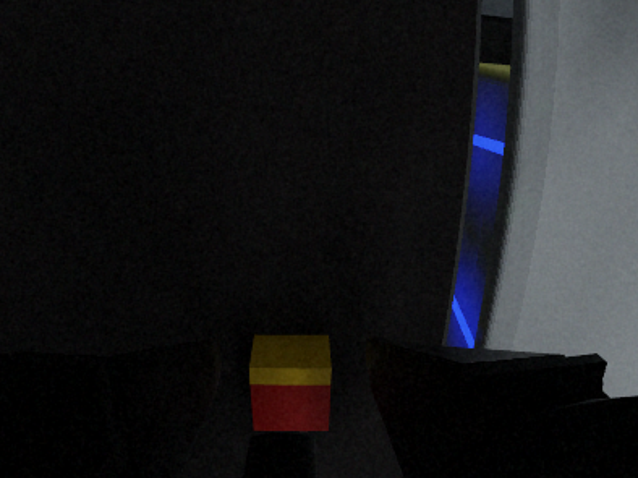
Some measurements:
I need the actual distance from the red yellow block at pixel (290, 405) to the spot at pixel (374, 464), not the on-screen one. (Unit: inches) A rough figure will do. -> 3
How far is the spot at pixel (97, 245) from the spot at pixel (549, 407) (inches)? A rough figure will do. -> 6
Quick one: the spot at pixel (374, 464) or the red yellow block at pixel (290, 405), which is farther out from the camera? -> spot at pixel (374, 464)
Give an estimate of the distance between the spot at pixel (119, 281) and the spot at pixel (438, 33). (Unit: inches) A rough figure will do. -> 5
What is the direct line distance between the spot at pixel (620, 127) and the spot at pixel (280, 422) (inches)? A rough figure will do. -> 6
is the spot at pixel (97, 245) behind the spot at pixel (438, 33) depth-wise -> yes
